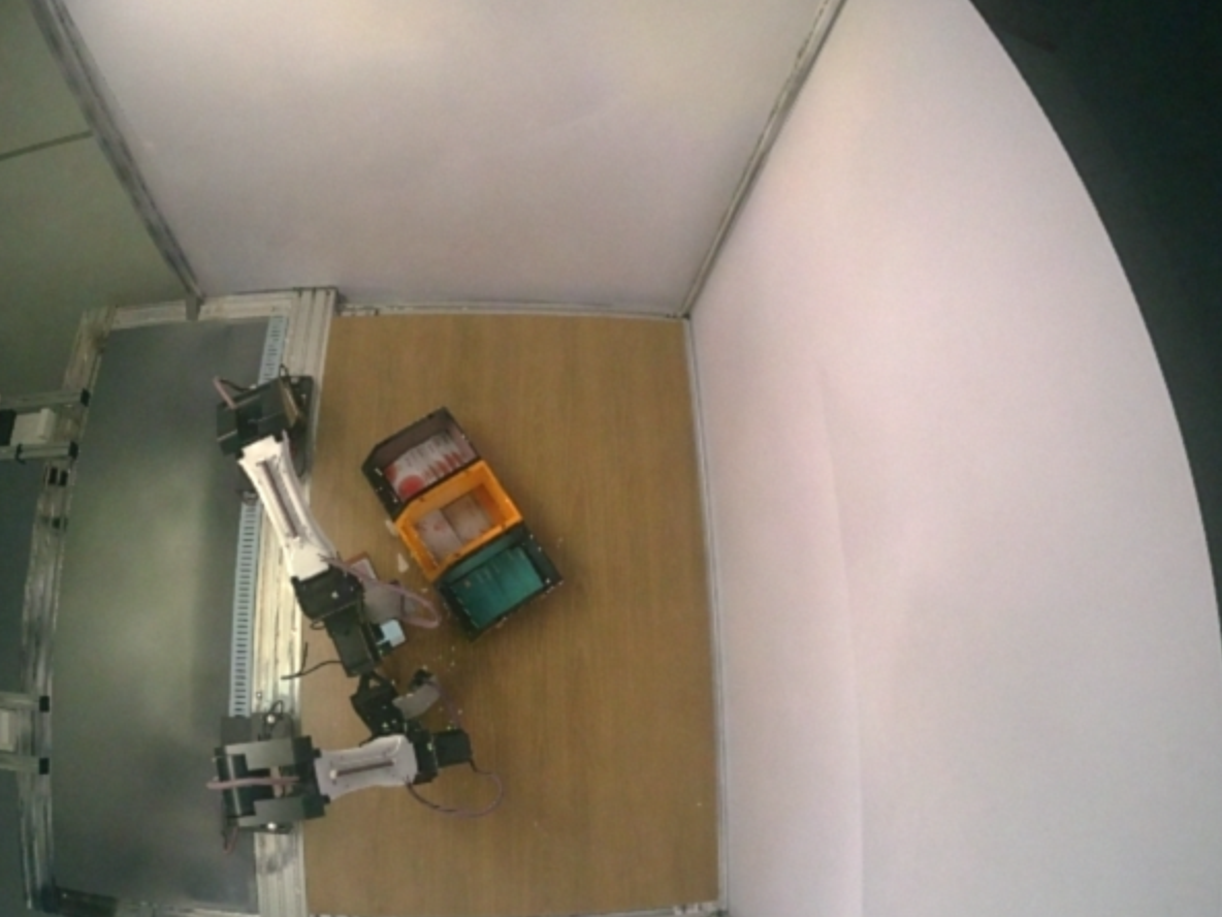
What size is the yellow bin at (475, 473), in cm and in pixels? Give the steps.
Real size ≈ 18.1 cm
Edges: (411, 549), (501, 489)
Size in pixels = sqrt((501 - 411)^2 + (549 - 489)^2) = 108 px
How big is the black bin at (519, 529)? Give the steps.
Real size ≈ 18.2 cm
Edges: (449, 611), (543, 551)
Size in pixels = sqrt((543 - 449)^2 + (611 - 551)^2) = 112 px
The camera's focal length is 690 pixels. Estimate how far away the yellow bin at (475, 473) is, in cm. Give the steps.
Distance from the camera = focal length * real size / size in pixels = 690 * 18.1 / 108 = 115.6 cm
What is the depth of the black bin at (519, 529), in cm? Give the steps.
Distance from the camera = focal length * real size / size in pixels = 690 * 18.2 / 112 = 112.1 cm
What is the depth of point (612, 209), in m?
1.079
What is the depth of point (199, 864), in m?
0.979
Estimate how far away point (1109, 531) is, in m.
0.370
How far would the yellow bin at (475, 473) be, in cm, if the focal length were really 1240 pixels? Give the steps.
Distance from the camera = focal length * real size / size in pixels = 1240 * 18.1 / 108 = 207.8 cm
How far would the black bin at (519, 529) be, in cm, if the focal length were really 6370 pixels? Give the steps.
Distance from the camera = focal length * real size / size in pixels = 6370 * 18.2 / 112 = 1035.1 cm
